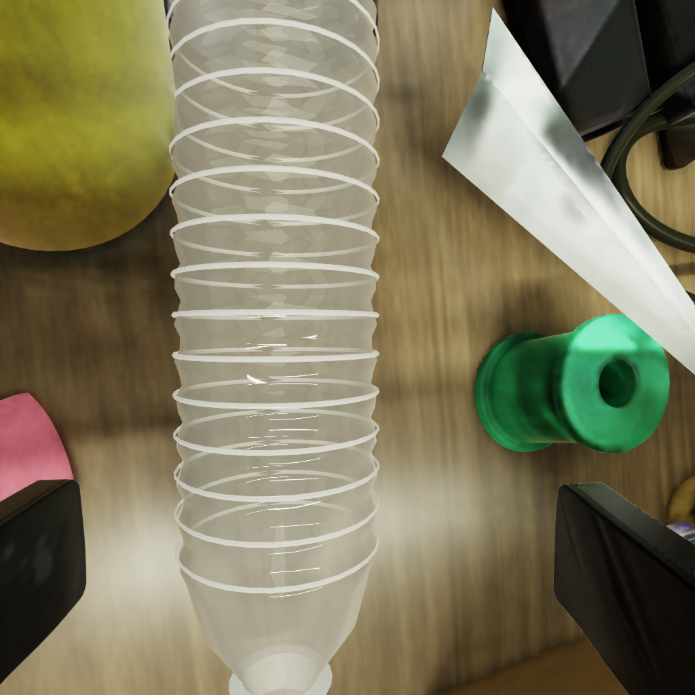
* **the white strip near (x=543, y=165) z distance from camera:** 14.9 cm
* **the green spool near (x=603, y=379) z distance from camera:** 18.4 cm
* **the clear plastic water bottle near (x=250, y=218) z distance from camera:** 11.4 cm
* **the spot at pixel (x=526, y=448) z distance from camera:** 20.2 cm
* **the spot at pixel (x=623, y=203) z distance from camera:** 14.9 cm
